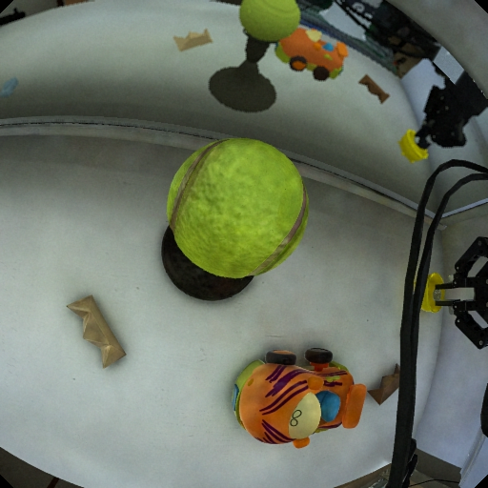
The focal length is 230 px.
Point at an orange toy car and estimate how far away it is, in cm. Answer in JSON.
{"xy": [292, 400], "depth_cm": 15.1}
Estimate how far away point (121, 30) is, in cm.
9.4
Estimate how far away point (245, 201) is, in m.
0.07
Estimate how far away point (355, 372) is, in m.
0.23
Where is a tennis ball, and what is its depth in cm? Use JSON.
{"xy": [262, 191], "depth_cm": 7.4}
